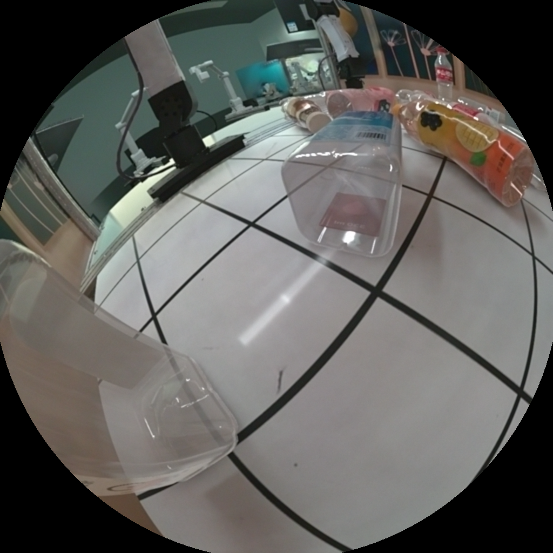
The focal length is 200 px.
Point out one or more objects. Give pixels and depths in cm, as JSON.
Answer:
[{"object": "clear plastic bottle", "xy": [357, 156], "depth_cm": 5.6}, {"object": "orange plastic bottle", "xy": [435, 125], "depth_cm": 10.6}, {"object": "brown plastic bottle", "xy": [303, 107], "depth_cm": 23.4}]

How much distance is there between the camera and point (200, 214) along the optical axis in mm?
184

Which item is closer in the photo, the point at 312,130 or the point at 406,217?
the point at 406,217

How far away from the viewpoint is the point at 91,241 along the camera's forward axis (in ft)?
1.221

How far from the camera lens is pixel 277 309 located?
0.312 ft

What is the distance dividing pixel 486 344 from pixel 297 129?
400 millimetres

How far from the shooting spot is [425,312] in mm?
69

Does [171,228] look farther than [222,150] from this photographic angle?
No

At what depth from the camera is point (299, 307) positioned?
3.62 inches

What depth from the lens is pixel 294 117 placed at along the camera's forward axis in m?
0.263

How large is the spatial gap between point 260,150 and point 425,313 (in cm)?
29.9

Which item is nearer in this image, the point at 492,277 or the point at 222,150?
the point at 492,277

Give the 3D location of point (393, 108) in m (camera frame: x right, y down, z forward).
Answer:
(0.164, -0.235, 0.166)

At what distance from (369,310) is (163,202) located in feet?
1.065

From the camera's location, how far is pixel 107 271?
203 millimetres

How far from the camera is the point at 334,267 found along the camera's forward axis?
99 mm

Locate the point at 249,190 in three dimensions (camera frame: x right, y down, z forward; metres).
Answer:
(-0.026, -0.084, 0.179)

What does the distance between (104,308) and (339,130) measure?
0.844 ft
